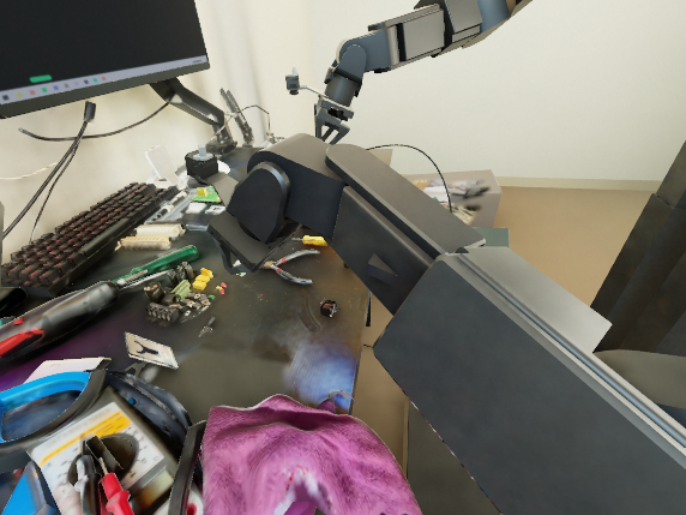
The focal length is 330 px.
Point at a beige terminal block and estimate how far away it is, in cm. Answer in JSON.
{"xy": [160, 243], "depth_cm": 60.2}
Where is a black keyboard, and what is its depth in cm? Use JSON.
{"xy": [42, 273], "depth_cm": 51.3}
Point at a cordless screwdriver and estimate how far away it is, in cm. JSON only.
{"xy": [37, 331], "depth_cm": 41.4}
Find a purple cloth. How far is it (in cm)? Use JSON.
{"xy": [250, 460], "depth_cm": 25.2}
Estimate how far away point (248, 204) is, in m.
0.31
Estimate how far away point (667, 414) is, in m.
0.12
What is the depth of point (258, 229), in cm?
32.7
